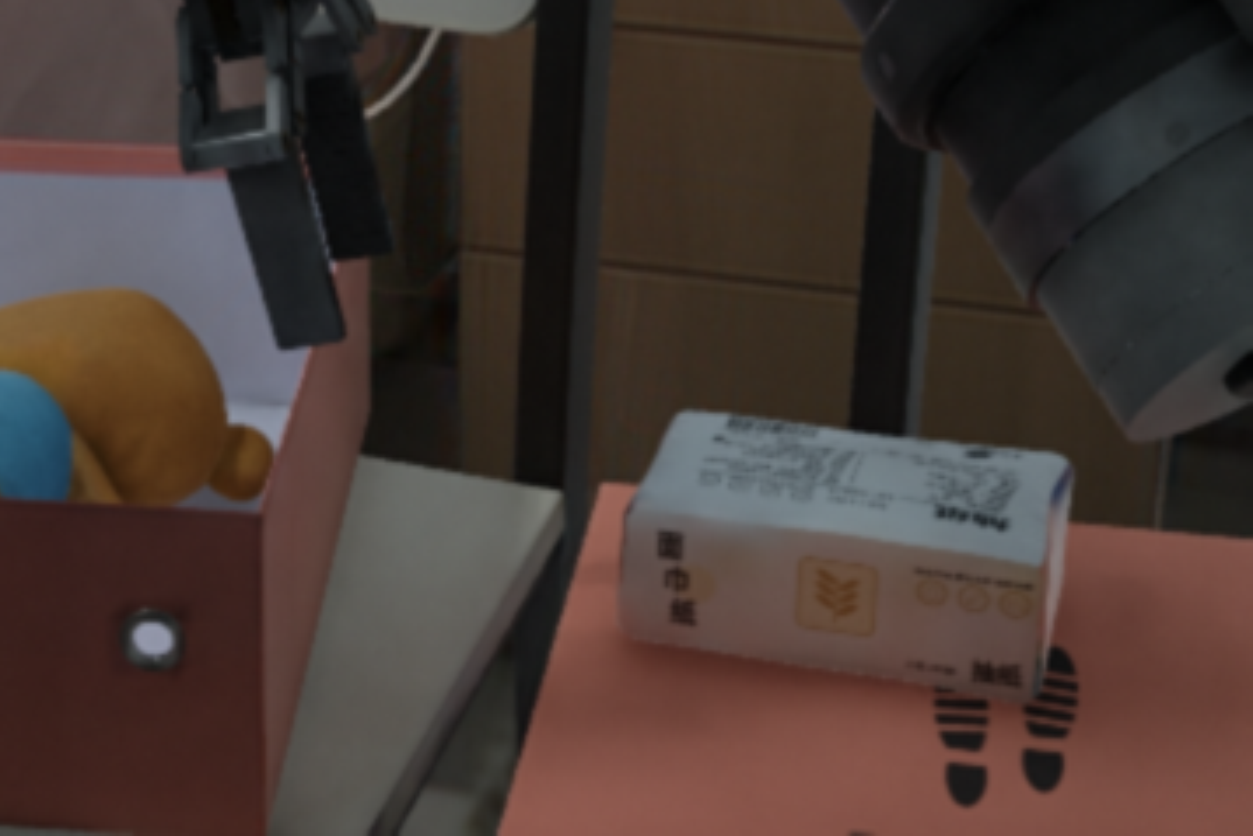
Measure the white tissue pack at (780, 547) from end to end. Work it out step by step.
True span: about 13.9 cm
Edge pixels: (623, 528), (1059, 581)
Span in pixels = sqrt((1059 - 623)^2 + (581 - 528)^2) = 439 px
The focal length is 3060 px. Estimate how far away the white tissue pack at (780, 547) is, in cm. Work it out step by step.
Distance from the camera = focal length * true span / span in pixels = 3060 * 13.9 / 439 = 96.9 cm
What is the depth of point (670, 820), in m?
0.917
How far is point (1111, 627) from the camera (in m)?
1.025
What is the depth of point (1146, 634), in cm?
102.1
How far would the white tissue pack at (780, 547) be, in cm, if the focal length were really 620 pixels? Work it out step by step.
Distance from the camera = focal length * true span / span in pixels = 620 * 13.9 / 439 = 19.6 cm
